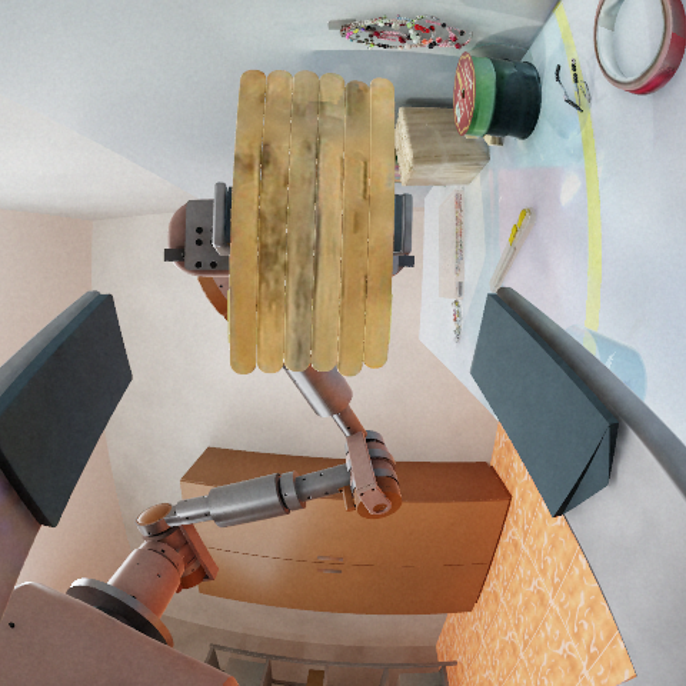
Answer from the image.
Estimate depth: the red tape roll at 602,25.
13.8 centimeters.
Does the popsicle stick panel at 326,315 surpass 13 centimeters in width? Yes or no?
No.
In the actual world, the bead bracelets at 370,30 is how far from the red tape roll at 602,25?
21.4 centimeters.
